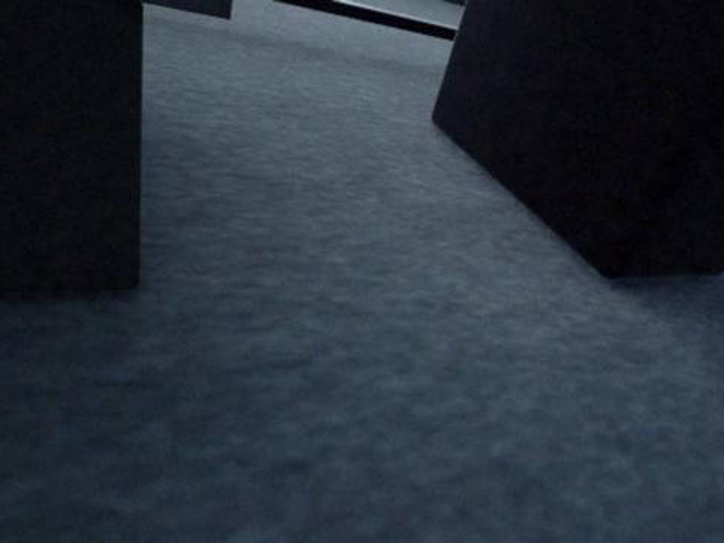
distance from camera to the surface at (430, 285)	19 inches
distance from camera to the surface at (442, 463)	12 inches
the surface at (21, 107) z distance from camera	11 inches
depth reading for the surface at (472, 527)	11 inches
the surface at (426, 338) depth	16 inches
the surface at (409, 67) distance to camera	48 inches
